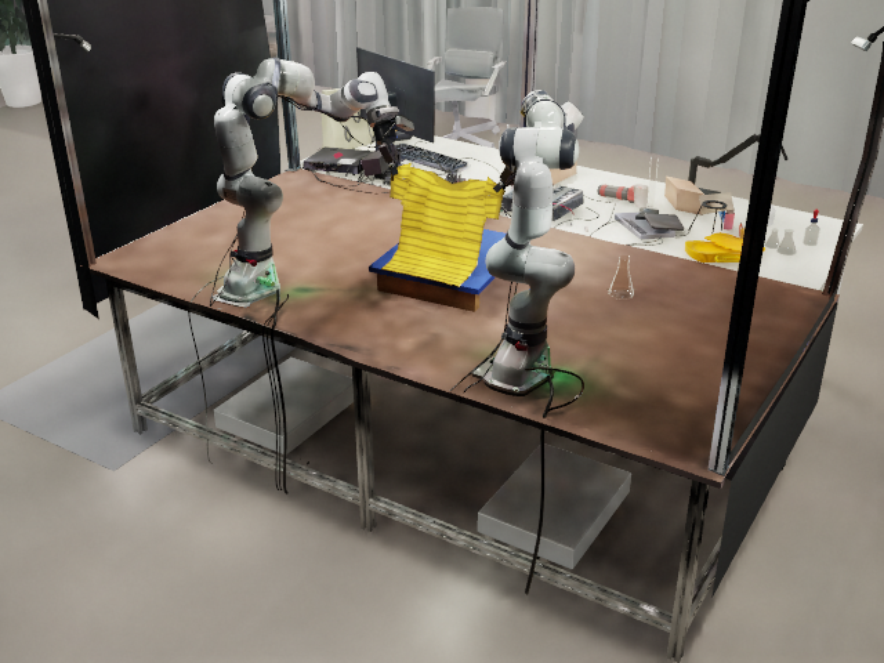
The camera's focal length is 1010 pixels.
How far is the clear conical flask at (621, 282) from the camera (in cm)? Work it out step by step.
Real size ~ 14.8 cm
Edge pixels: (621, 255), (621, 299)
Size in pixels = 299 - 255 = 44 px
Distance = focal length * real size / size in pixels = 1010 * 14.8 / 44 = 339.7 cm
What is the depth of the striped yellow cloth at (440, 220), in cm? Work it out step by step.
Real size ~ 35.3 cm
Edge pixels: (430, 280), (448, 181)
Size in pixels = sqrt((448 - 430)**2 + (280 - 181)**2) = 101 px
Distance = focal length * real size / size in pixels = 1010 * 35.3 / 101 = 353.0 cm
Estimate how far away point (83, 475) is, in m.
3.765
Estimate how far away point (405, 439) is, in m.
3.957
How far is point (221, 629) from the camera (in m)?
3.091
